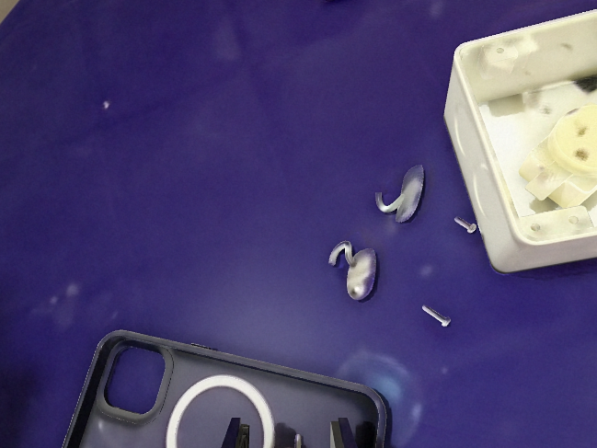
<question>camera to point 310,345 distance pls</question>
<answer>20.8 centimetres</answer>
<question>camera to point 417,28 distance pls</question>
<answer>27.2 centimetres</answer>
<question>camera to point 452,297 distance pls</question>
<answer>20.4 centimetres</answer>
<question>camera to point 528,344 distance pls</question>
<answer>19.0 centimetres</answer>
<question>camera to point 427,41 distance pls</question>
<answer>26.6 centimetres</answer>
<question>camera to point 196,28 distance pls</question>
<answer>31.1 centimetres</answer>
